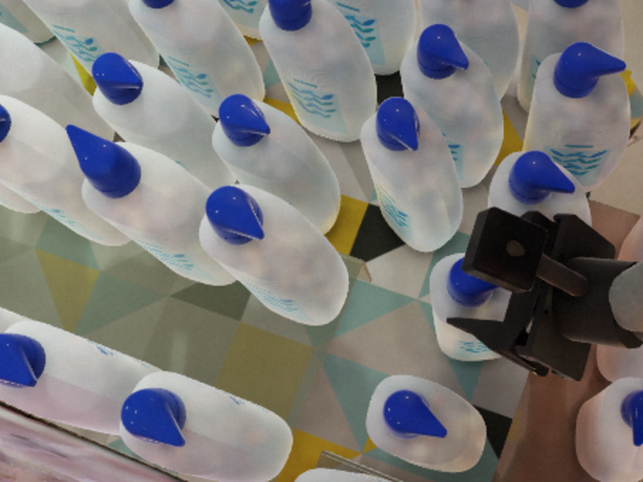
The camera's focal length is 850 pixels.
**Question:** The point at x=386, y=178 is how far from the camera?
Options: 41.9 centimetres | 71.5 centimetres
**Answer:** 71.5 centimetres

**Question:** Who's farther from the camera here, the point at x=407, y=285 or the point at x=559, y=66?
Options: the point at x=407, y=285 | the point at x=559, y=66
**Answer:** the point at x=407, y=285

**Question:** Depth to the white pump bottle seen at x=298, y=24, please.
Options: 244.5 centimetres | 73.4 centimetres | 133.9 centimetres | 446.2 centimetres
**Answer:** 73.4 centimetres

